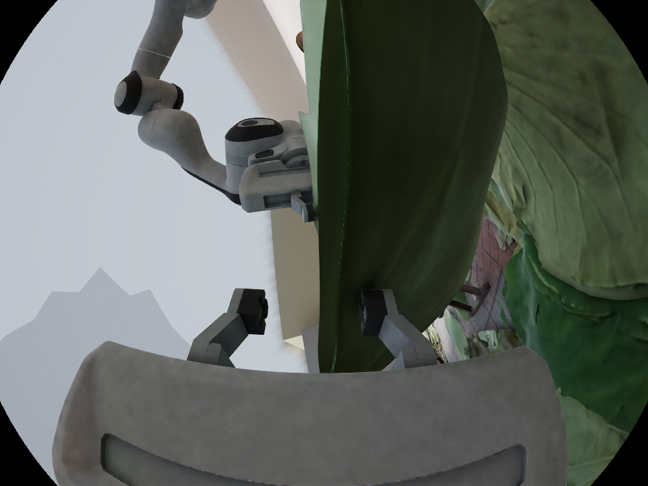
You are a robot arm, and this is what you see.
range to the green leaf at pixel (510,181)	30.1 centimetres
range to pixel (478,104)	9.3 centimetres
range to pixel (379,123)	7.6 centimetres
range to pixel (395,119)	7.8 centimetres
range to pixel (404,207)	10.2 centimetres
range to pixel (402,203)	10.1 centimetres
